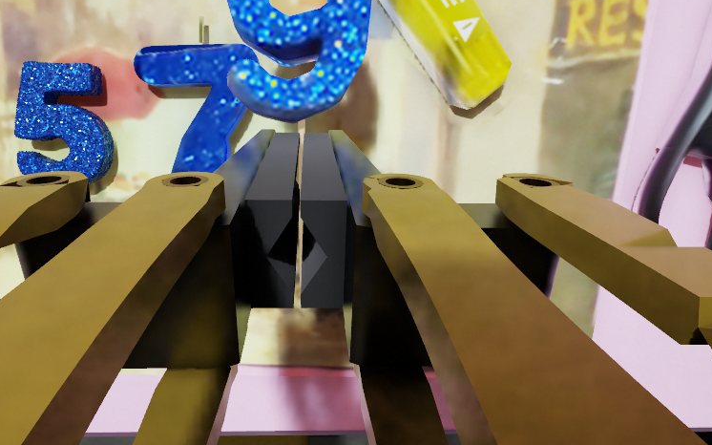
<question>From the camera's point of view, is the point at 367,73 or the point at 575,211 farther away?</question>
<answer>The point at 367,73</answer>
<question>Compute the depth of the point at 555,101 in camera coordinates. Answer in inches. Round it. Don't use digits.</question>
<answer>Seven inches</answer>
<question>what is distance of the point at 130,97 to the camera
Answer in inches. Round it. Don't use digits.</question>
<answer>Six inches</answer>
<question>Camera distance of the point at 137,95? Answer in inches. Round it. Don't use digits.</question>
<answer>Six inches</answer>
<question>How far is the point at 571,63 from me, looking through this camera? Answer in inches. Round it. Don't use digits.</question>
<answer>Seven inches</answer>
